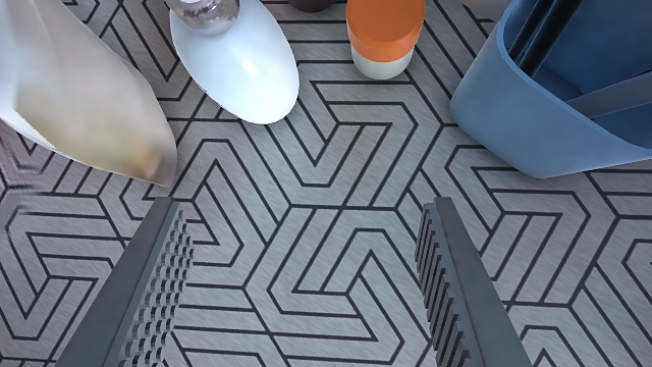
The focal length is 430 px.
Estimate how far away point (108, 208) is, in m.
0.270
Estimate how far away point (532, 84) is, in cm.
15.3
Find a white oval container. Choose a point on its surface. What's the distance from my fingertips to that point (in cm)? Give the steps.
Where the fingertips would meet: pixel (305, 216), depth ~ 13.1 cm
White oval container: pixel (245, 60), depth ~ 19.4 cm
Ahead = object depth - fingertip depth = 19.4 - 13.1 = 6.3 cm
Right of the fingertips ~ -3.0 cm
Down from the fingertips ~ -6.5 cm
Straight-line distance = sqrt(ahead**2 + right**2 + down**2) = sqrt(6.3**2 + (-3.0)**2 + (-6.5)**2) = 9.5 cm
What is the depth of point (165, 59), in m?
0.274
